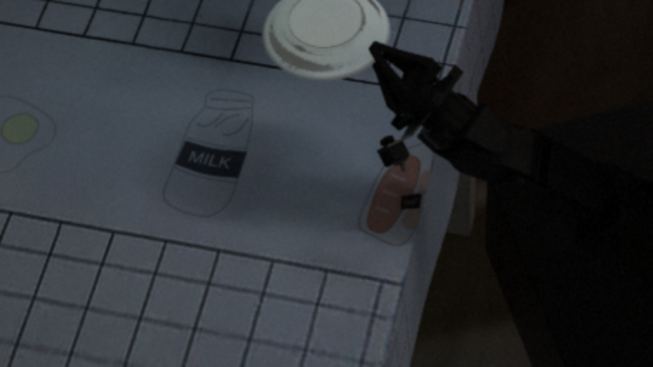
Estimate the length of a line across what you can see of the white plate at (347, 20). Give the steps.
True size ≈ 15.7 cm
Edges: (261, 32), (389, 32)
Size in pixels = 389 − 261 = 128 px
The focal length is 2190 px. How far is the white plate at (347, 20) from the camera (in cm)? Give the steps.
Depth = focal length × true size ÷ size in pixels = 2190 × 15.7 ÷ 128 = 268.6 cm
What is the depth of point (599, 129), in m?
3.484
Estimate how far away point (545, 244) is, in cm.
335.0
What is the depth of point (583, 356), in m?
3.222
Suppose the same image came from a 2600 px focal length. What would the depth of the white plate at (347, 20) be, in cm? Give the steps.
Depth = focal length × true size ÷ size in pixels = 2600 × 15.7 ÷ 128 = 318.9 cm
